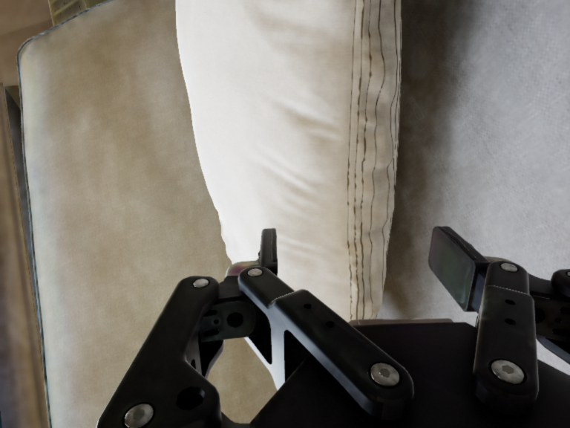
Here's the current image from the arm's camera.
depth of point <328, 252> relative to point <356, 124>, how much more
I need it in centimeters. 5.0 centimetres
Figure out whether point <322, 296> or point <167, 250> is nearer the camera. Point <322, 296>
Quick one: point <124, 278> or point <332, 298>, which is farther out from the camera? Point <124, 278>
